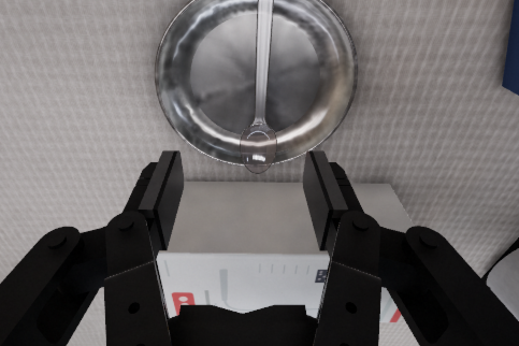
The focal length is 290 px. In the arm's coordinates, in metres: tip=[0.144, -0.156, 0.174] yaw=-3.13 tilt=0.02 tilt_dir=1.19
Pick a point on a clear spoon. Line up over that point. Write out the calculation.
Clear spoon: at (256, 155)
Spot straight below the gripper: (244, 82)
Error right in the image ≈ 0.009 m
Error up in the image ≈ -0.059 m
Image right, in the arm's axes = (cos(yaw), sin(yaw)) = (cos(-3.13), sin(-3.13)) = (-1.000, -0.012)
Image up, in the arm's axes = (-sin(yaw), cos(yaw)) = (0.012, -1.000)
Move = error right × image right + error up × image up = 0.009 × (-1.000, -0.012) + (-0.059) × (0.012, -1.000) = (-0.010, 0.059) m
Target = tip + move = (0.144, -0.156) + (-0.010, 0.059) = (0.134, -0.097) m
Length of the move = √((-0.010)² + 0.059²) = 0.060 m
Lined up before moving (within 0.02 m)? 0.060 ≥ 0.02, so no
